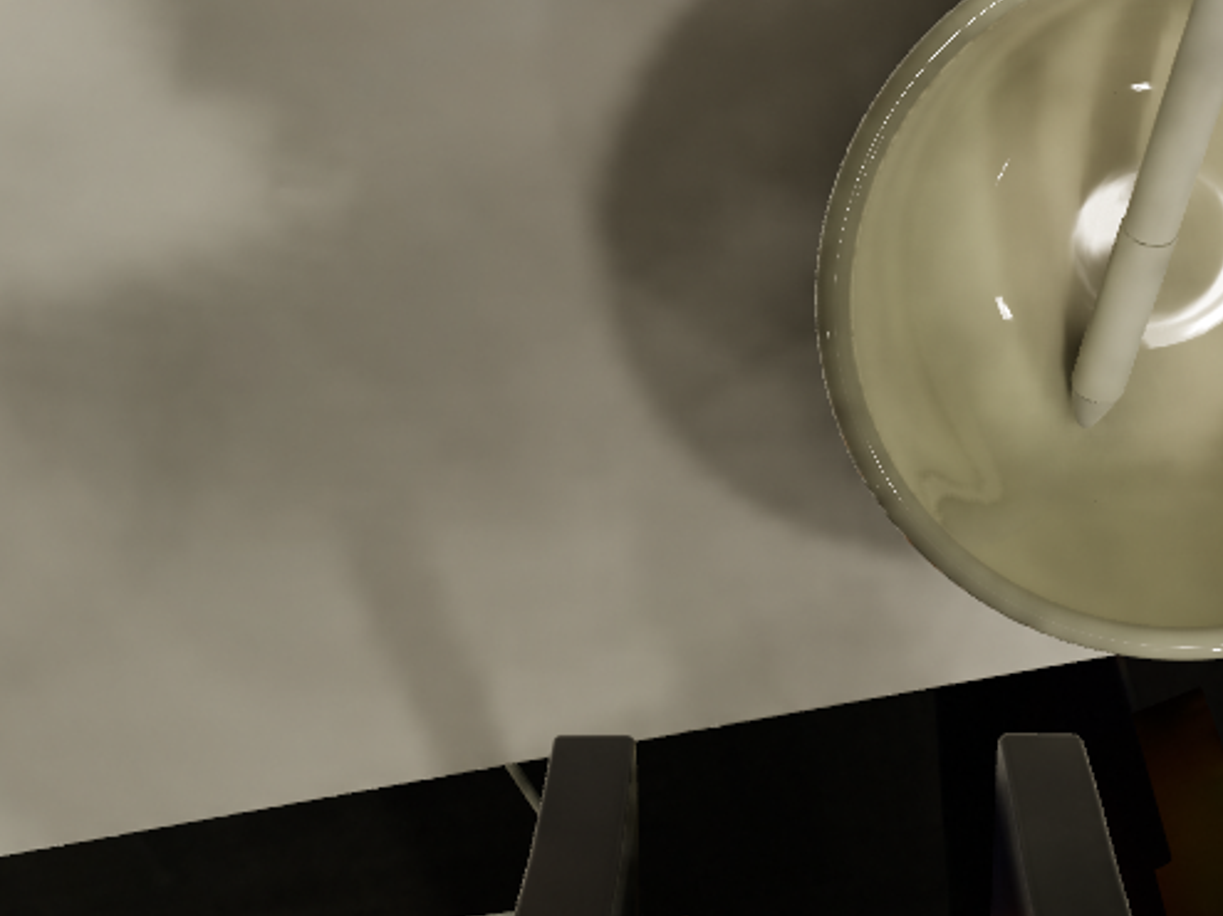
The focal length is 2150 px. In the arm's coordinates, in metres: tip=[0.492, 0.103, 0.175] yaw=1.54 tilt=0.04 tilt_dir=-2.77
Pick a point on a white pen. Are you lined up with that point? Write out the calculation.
White pen: at (1187, 102)
Spot straight below the gripper: (812, 262)
Gap right in the picture: about 0.063 m
Gap up in the picture: about 0.041 m
Picture right, in the arm's axes = (cos(yaw), sin(yaw)) = (cos(1.54), sin(1.54)) = (0.031, 1.000)
Picture up, in the arm's axes = (-sin(yaw), cos(yaw)) = (-1.000, 0.031)
Move = gap right * picture right + gap up * picture up = 0.063 * (0.031, 1.000) + 0.041 * (-1.000, 0.031) = (-0.039, 0.064) m
New position = tip + move = (0.492, 0.103) + (-0.039, 0.064) = (0.453, 0.167) m
Length of the move = sqrt((-0.039)^2 + 0.064^2) = 0.075 m
Lined up (within 0.02 m)? 0.075 >= 0.02, so no
